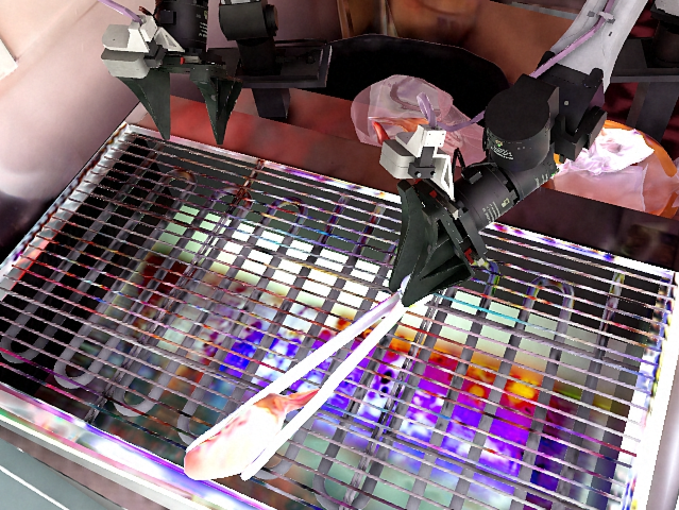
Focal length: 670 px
depth from camera for the plump tapered food @ (230, 456)
I need it in m.
approx. 0.645 m

Please report the distance between the lens and the orange basket @ (661, 152). I need it in m.
approx. 0.973 m

In the actual world, the grill rack @ (41, 222) is how far from the plump tapered food @ (230, 456) (m)?
approx. 0.454 m

what is distance of the grill rack @ (41, 222) to the camera
I need it in m.
approx. 0.900 m

Kindly provide the distance between the orange basket @ (661, 152) and the translucent plastic wrapping @ (651, 179). I need it in m.
approx. 0.048 m

